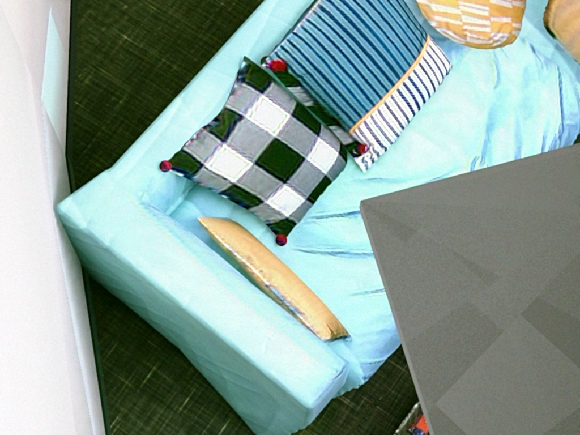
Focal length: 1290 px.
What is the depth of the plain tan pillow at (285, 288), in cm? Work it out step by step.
True size ~ 49.9 cm
Opposite edges: (213, 216), (337, 340)
Size in pixels = sqrt((337 - 213)**2 + (340 - 216)**2) = 175 px
Depth = focal length * true size / size in pixels = 1290 * 49.9 / 175 = 367.8 cm
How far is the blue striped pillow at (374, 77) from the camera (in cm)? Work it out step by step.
True size ~ 46.2 cm
Opposite edges: (309, 5), (412, 118)
Size in pixels = sqrt((412 - 309)**2 + (118 - 5)**2) = 153 px
Depth = focal length * true size / size in pixels = 1290 * 46.2 / 153 = 389.5 cm
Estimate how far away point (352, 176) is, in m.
3.831
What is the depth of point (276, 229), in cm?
373.9
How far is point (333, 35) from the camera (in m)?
3.664
